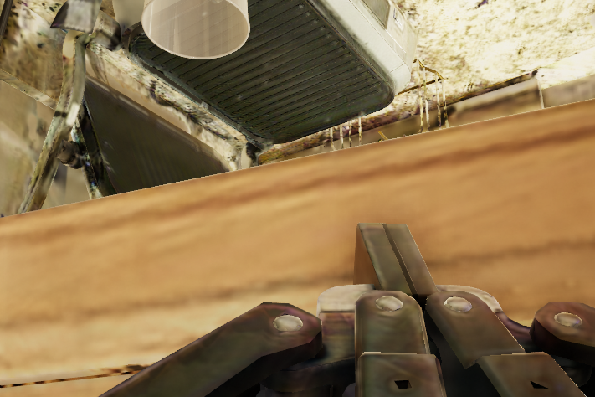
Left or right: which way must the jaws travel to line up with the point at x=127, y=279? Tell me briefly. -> The answer is left.
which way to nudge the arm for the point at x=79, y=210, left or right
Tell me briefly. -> The answer is left.
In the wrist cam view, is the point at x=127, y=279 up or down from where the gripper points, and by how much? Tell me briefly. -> Moving 2.3 cm down aligns it.
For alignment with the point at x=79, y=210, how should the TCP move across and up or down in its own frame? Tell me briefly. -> Move 8.6 cm to the left and 1.1 cm down.
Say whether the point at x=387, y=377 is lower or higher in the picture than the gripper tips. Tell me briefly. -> The point at x=387, y=377 is lower in the picture.
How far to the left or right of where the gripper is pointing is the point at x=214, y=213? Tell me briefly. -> Around 4.1 cm to the left.
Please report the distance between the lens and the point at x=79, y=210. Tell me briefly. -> It's 23.0 cm away.
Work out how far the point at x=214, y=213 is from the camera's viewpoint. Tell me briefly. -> That's 21.0 cm.
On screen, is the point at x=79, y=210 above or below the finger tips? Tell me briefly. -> In the frame, the point at x=79, y=210 is above the finger tips.
